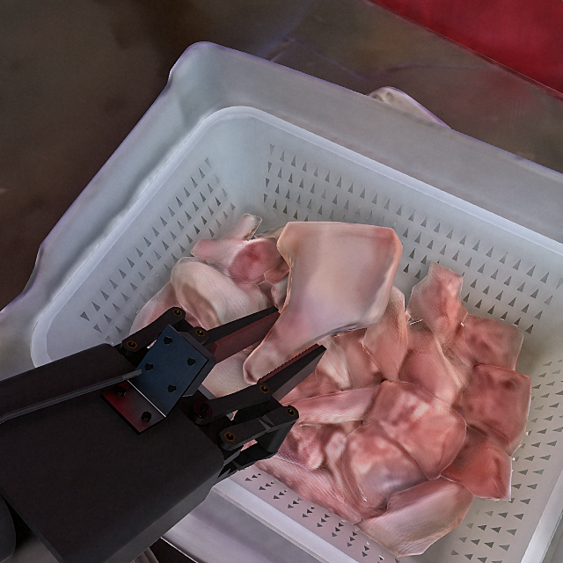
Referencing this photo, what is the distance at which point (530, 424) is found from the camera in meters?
0.422

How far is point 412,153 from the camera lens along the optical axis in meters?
0.460

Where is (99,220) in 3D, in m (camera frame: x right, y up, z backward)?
(-0.126, 0.042, -0.445)

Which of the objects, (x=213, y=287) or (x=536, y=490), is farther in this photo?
(x=213, y=287)

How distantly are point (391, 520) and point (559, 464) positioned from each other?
10.8 cm

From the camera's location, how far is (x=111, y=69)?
0.636 metres

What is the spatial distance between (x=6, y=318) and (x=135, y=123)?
262 millimetres

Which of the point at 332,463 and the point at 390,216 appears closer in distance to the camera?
the point at 332,463

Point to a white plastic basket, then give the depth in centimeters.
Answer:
(238, 132), 49.3 centimeters

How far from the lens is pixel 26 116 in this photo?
0.615 meters

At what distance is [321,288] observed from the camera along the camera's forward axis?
435 mm

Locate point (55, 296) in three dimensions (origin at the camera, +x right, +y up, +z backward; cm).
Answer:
(-15.4, -1.0, -43.7)

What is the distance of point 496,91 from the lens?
0.599m

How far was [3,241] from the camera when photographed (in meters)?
0.555

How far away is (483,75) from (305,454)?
1.312ft

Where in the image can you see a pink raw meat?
[361, 257]

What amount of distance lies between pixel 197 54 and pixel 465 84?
0.267 metres

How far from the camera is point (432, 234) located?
1.516ft

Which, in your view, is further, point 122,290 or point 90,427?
point 122,290
